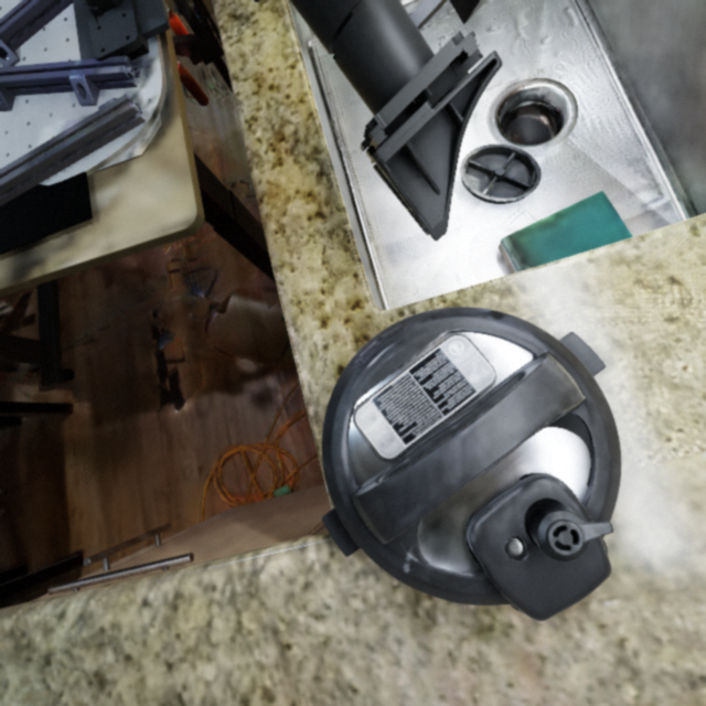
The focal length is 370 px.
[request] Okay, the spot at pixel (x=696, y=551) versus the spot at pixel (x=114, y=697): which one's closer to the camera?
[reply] Between the spot at pixel (x=696, y=551) and the spot at pixel (x=114, y=697), the one that comes first in depth is the spot at pixel (x=696, y=551).
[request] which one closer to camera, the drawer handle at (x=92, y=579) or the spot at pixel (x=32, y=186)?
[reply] Depth-wise, of the drawer handle at (x=92, y=579) and the spot at pixel (x=32, y=186), the nearer is the drawer handle at (x=92, y=579).
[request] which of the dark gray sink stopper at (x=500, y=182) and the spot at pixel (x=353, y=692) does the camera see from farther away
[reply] Comparing how far the dark gray sink stopper at (x=500, y=182) and the spot at pixel (x=353, y=692) are from the camera, the farther is the dark gray sink stopper at (x=500, y=182).
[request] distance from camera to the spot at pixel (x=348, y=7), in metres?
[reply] The z-distance from the camera to the spot at pixel (x=348, y=7) is 0.242 metres.
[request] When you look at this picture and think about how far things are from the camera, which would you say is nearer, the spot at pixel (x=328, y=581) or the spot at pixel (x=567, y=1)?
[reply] In this photo, of the spot at pixel (x=328, y=581) and the spot at pixel (x=567, y=1), the one closer to the camera is the spot at pixel (x=328, y=581).
